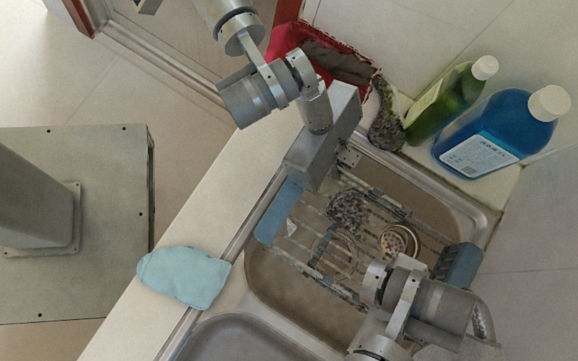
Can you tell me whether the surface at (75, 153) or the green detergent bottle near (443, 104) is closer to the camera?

The green detergent bottle near (443, 104).

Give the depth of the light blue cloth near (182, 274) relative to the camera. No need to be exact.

31 inches.

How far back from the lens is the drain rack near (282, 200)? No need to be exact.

32 inches.

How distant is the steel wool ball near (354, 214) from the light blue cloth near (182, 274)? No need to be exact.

13 inches.

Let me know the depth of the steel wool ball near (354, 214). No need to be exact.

34 inches.

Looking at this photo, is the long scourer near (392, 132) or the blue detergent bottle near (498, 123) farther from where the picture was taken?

The long scourer.

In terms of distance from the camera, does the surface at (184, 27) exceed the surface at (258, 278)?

Yes.

